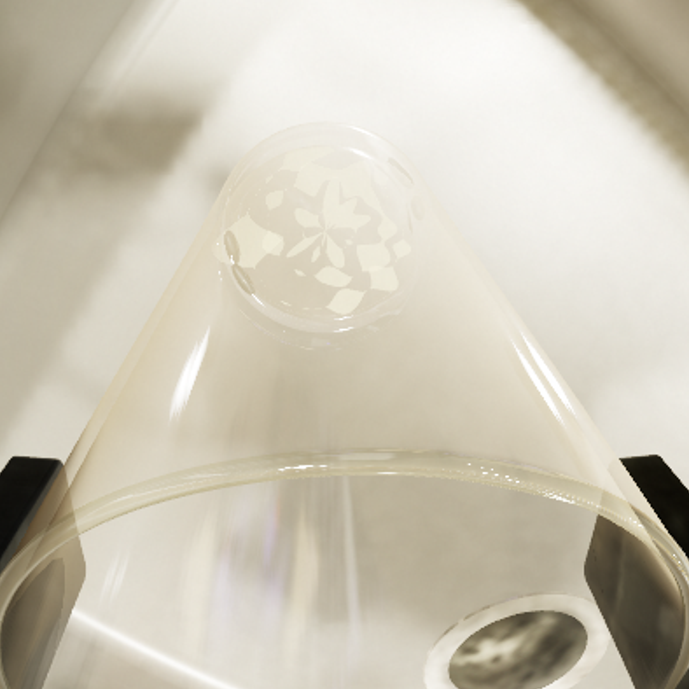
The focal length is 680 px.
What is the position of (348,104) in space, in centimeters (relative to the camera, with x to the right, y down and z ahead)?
(0.2, -8.6, 23.4)

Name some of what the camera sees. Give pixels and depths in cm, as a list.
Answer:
- clear glass [306, 576]: 12.3 cm

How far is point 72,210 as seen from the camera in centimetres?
24.6

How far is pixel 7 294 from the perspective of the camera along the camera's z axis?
10.19 inches

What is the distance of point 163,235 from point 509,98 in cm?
14.1

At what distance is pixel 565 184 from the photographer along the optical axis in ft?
0.821

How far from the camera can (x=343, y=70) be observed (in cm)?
22.9

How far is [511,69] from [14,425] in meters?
0.260

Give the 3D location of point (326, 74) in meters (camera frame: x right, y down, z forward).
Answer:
(-0.006, -0.096, 0.229)

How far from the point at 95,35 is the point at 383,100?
0.104 metres

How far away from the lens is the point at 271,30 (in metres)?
0.222

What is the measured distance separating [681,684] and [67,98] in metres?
0.239

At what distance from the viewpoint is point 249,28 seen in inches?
8.69

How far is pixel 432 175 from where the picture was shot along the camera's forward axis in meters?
0.247

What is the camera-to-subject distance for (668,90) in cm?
22.1
